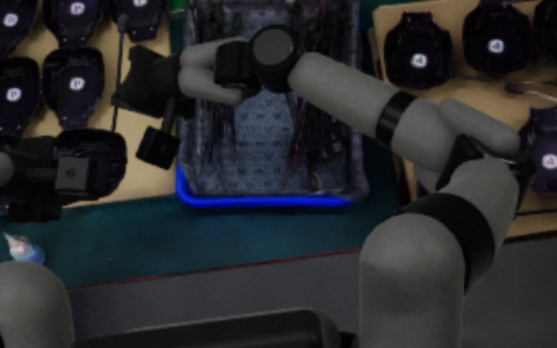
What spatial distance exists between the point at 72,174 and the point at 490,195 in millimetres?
472

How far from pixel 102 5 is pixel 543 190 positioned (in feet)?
2.273

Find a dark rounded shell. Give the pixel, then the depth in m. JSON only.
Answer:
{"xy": [499, 53], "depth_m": 1.405}

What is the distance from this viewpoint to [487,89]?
1.396 metres

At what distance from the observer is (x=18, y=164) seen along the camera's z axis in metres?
1.154

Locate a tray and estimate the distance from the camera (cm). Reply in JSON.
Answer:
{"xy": [347, 178], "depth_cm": 140.4}

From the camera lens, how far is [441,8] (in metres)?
1.450

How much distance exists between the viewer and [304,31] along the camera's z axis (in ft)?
4.932

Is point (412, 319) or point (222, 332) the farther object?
point (412, 319)

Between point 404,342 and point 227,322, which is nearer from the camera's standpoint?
point 227,322

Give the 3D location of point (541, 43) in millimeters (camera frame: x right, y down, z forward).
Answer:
(362, -180, 1405)

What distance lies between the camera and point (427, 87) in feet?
4.505

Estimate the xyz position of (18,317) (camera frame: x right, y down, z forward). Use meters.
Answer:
(-0.202, 0.112, 0.797)

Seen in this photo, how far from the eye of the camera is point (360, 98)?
3.620 feet

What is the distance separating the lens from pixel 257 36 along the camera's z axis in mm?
1159

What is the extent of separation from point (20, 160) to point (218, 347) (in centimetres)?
55.7

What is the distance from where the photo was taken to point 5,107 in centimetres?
149.8

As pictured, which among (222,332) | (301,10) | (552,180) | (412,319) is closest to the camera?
(222,332)

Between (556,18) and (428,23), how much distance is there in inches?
6.93
